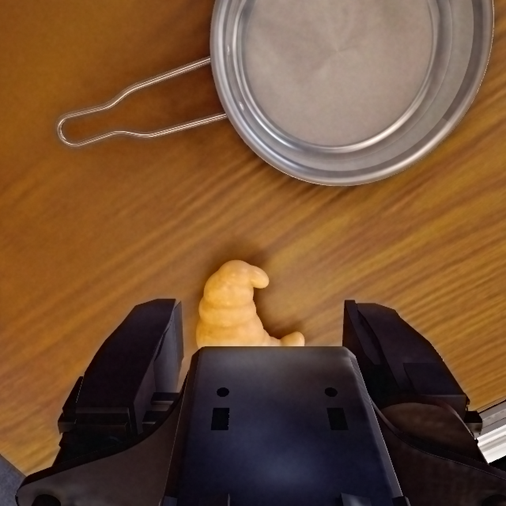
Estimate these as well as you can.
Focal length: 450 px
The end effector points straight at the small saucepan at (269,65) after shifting 0 cm right and 8 cm up.
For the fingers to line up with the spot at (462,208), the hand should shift 9 cm right.
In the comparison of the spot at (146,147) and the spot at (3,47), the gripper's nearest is the spot at (146,147).
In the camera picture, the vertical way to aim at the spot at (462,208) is up.
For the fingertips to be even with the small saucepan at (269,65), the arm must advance 8 cm.
